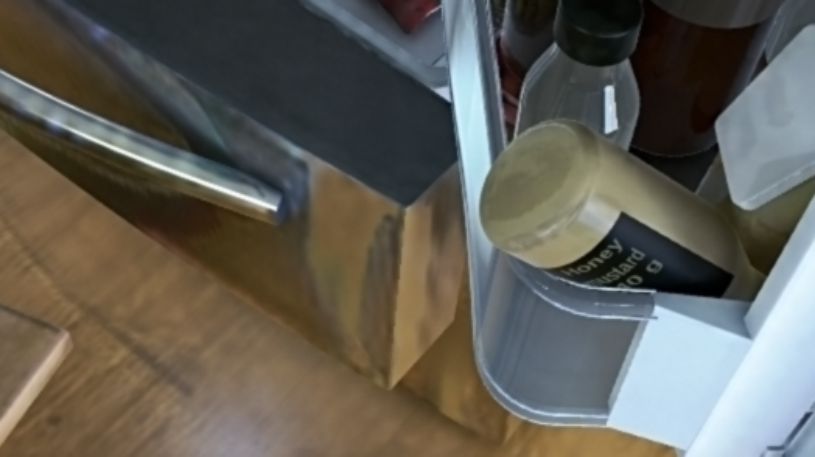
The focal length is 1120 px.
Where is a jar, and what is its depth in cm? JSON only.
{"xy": [594, 218], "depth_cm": 37.8}
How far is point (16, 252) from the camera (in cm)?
149.2
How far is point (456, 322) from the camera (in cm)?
121.9
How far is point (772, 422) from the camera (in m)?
0.45
